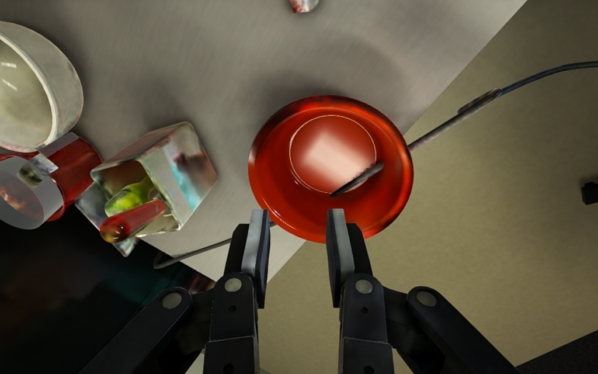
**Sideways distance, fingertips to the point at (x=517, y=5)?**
17.9 centimetres right.

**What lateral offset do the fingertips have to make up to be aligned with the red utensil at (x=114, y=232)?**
12.4 centimetres left.

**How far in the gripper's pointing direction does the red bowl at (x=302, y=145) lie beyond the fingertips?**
20.7 centimetres.

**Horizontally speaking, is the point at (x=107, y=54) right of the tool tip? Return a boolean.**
False

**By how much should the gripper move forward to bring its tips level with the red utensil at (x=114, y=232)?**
5.3 centimetres.

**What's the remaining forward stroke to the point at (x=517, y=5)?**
19.3 centimetres.

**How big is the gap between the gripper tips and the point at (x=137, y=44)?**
30.6 centimetres.

